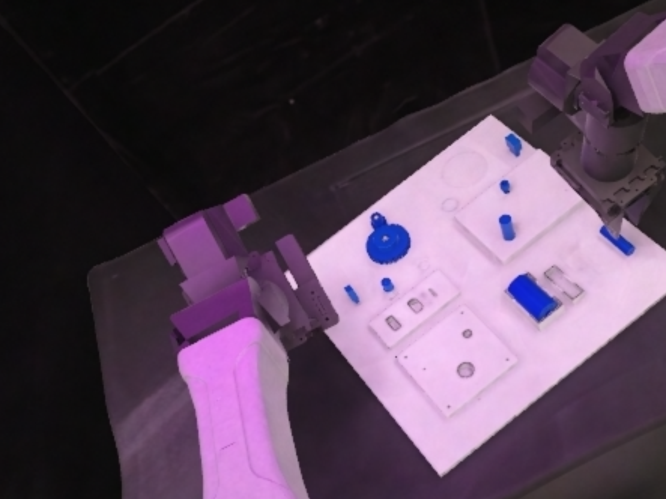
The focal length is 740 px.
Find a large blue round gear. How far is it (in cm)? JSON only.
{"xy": [390, 256], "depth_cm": 99.5}
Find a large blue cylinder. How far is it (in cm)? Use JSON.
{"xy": [525, 289], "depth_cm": 89.0}
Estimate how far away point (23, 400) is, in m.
1.45
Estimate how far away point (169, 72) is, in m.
1.33
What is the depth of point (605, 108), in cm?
64.6
